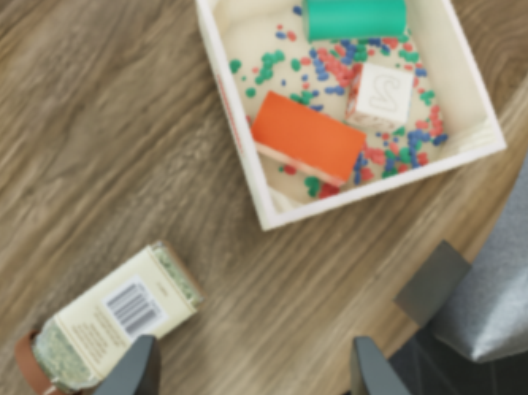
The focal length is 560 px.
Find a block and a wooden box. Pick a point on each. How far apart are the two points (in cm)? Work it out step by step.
Block: pixel (384, 89), depth ≈ 30.5 cm
Wooden box: pixel (232, 3), depth ≈ 30.7 cm
Gap across the image ≈ 9.9 cm
Depth gap = 30.7 - 30.5 = 0.2 cm
Total distance = sqrt(gap across the image^2 + depth gap^2) = sqrt(9.9^2 + 0.2^2) = 9.9 cm
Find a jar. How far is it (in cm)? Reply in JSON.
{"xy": [108, 330], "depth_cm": 26.9}
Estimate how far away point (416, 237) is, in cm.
33.1
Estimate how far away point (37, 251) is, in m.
0.314
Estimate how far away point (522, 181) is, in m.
1.000
